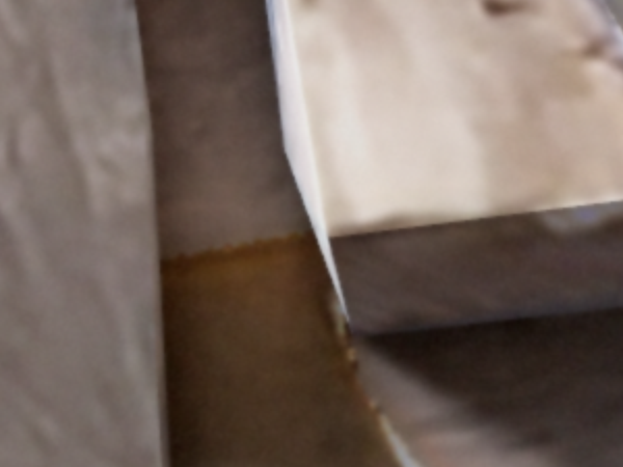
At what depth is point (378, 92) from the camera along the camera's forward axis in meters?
0.17

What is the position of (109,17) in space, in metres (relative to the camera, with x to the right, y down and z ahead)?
(-0.036, -0.039, 0.186)

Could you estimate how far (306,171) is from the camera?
0.18 meters

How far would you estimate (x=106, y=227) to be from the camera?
0.17 m

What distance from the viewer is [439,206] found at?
0.525ft

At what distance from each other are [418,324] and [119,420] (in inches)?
2.44

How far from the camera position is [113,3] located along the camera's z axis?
7.38 inches

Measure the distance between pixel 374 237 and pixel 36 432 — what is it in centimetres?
5.8

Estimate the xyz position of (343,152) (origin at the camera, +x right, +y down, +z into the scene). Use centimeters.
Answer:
(0.5, -1.3, 16.4)

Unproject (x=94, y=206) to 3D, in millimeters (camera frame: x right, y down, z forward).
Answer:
(-35, -4, 169)

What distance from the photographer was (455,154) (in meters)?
0.16

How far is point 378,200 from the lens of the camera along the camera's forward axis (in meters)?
0.16

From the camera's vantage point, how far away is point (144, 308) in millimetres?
162

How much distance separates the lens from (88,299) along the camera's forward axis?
161 mm

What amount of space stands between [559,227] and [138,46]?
7.9cm
